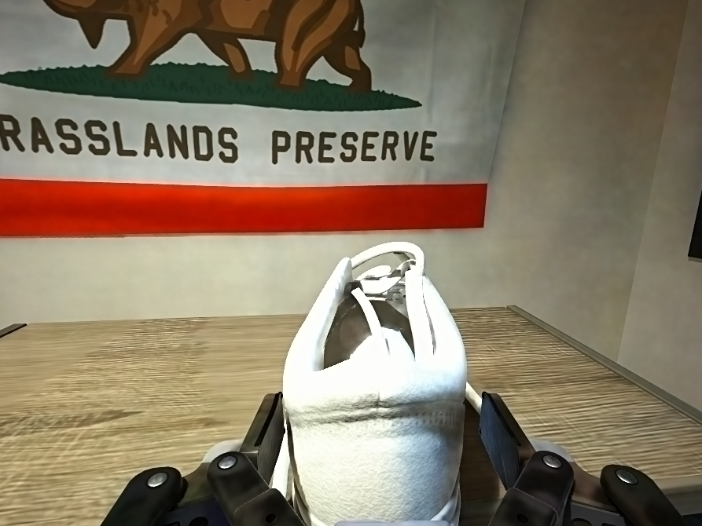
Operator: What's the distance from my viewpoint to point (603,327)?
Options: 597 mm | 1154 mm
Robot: 1154 mm
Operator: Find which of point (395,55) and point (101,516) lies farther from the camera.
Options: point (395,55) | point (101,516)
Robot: point (395,55)
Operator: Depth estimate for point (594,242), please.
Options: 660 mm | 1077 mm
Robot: 1077 mm
